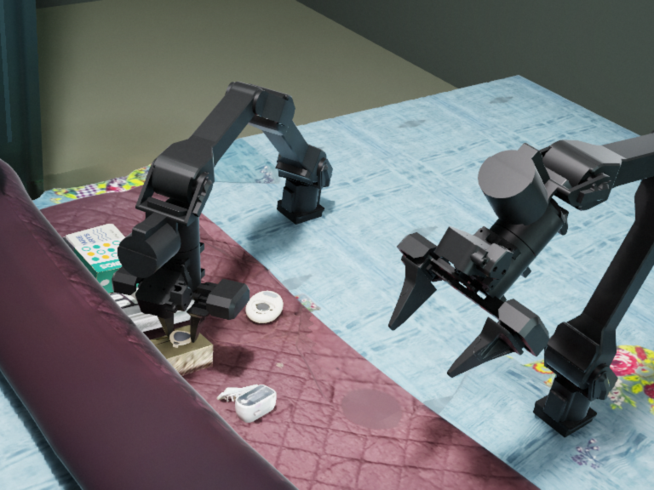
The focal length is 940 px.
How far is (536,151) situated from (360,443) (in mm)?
497

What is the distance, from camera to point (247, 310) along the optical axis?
145.4cm

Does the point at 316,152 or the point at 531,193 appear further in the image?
the point at 316,152

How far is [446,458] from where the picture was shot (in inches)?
48.26

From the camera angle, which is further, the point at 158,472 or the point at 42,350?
the point at 42,350

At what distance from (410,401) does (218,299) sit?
0.313 metres

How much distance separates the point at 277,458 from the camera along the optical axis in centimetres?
119.5

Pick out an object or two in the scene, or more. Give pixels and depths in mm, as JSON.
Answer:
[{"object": "pulse oximeter", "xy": [259, 403], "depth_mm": 1241}]

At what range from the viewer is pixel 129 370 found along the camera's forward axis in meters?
1.140

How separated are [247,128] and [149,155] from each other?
391 mm

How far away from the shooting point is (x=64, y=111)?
10.100 ft

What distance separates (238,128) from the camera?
127.5 centimetres

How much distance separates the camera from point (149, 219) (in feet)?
3.813

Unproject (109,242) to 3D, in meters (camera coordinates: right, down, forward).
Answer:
(-0.339, -0.003, 1.445)

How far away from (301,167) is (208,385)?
45.8cm

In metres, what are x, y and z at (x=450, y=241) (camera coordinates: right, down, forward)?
(0.125, -0.004, 0.949)

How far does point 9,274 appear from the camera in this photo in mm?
1278

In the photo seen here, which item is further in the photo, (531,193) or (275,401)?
(275,401)
